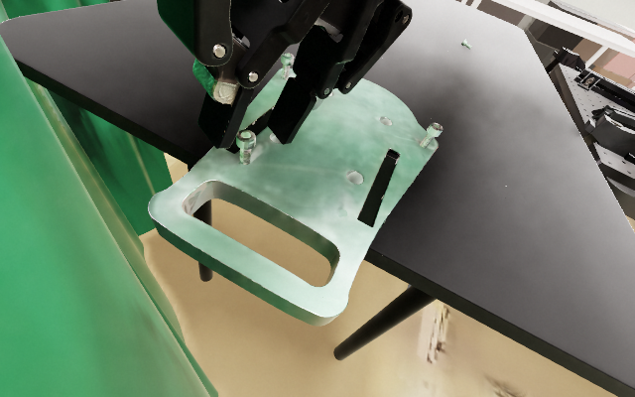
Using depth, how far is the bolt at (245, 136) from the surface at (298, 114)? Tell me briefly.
roughly 3.9 cm
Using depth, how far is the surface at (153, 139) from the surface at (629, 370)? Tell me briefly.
roughly 39.8 cm
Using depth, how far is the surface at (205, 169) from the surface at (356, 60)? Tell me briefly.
roughly 12.2 cm
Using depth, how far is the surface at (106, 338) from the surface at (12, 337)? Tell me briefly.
roughly 5.9 cm
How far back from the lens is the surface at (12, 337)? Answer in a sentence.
Its depth is about 7.0 cm.
